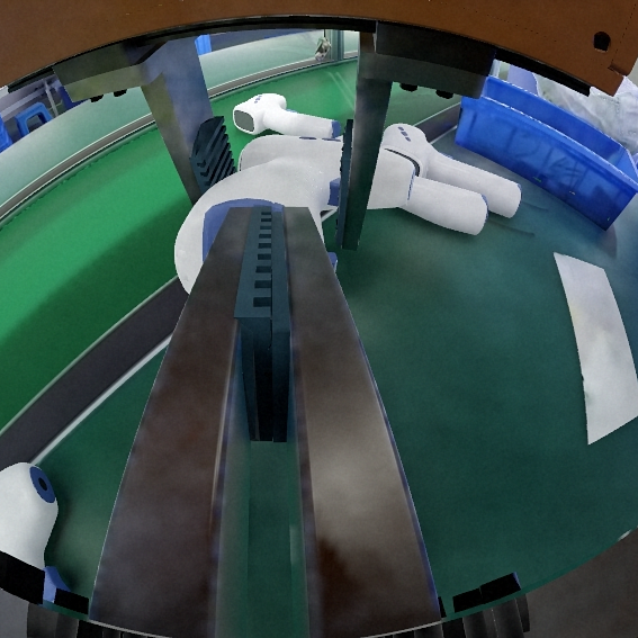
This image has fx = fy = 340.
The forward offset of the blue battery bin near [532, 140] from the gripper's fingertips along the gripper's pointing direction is twenty-five centimetres.
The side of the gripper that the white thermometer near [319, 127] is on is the right.
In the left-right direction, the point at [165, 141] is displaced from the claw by three centimetres left.
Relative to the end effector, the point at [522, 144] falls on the right.
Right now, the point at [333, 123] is thirty-three centimetres from the gripper tips.
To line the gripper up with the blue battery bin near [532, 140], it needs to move twenty-nine centimetres right.
